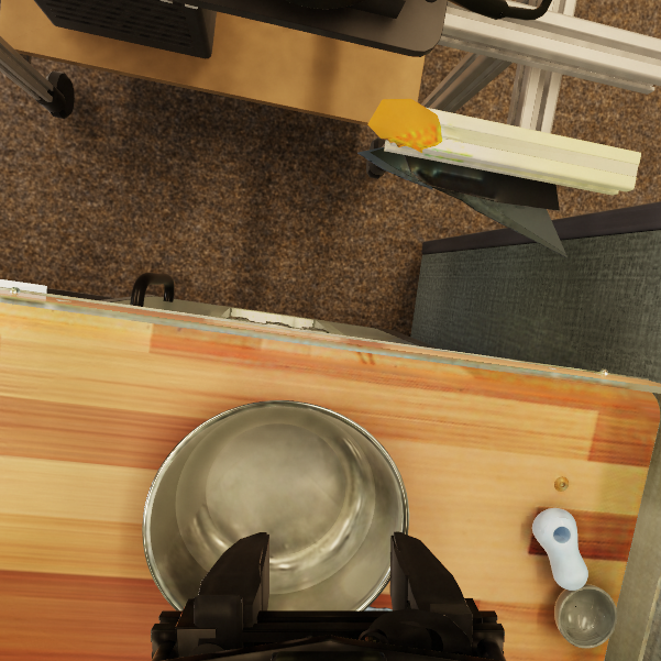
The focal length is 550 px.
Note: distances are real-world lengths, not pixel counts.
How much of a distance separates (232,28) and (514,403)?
20.06 inches

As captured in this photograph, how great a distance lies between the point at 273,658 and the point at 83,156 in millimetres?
762

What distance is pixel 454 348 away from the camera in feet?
2.191

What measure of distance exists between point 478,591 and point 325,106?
0.512 m

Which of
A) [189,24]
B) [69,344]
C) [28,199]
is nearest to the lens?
[69,344]

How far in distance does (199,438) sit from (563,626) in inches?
9.34

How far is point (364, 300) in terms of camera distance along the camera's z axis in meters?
0.813

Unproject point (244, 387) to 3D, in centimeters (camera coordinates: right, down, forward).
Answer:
(-4.4, 3.0, 27.7)

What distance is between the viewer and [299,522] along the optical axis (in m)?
0.286

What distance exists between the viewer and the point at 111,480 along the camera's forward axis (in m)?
0.273

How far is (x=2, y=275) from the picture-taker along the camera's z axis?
0.748 meters

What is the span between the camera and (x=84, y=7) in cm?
51.3

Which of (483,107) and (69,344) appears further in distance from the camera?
(483,107)

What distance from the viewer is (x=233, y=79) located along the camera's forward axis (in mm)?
601

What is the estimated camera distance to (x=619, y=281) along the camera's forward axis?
40.2 centimetres

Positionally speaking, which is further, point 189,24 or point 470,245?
point 470,245

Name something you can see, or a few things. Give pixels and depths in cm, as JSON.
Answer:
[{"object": "measuring scoop", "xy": [574, 620], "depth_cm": 31.0}]

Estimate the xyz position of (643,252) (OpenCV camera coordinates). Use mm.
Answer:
(220, -54, 382)
